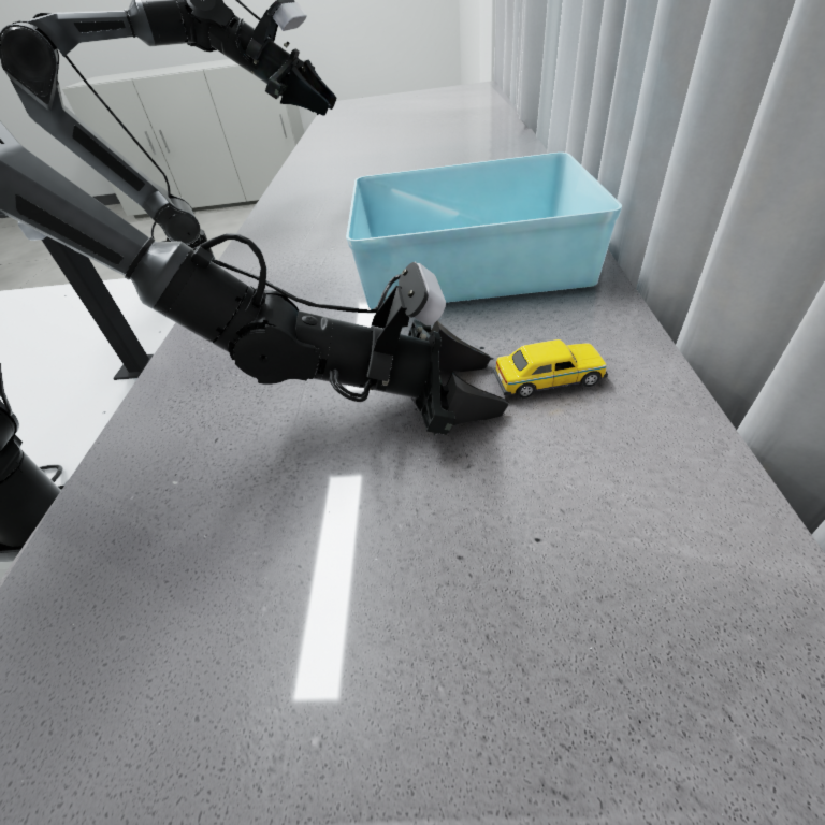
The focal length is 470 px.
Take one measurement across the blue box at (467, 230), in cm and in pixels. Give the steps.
Actual span ≈ 30.9 cm
Edges: (348, 244), (619, 214)
Span in pixels = √((619 - 348)² + (244 - 214)²) = 273 px
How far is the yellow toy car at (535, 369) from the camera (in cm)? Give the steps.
Actual span ≈ 10.5 cm
Edges: (495, 377), (602, 357)
Span in pixels = √((602 - 495)² + (377 - 357)²) = 109 px
Distance from the camera = focal length · actual span / span in pixels = 470 · 10.5 / 109 = 45.3 cm
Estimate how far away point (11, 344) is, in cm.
85.6
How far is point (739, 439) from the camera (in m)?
0.400
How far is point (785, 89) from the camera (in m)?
0.333
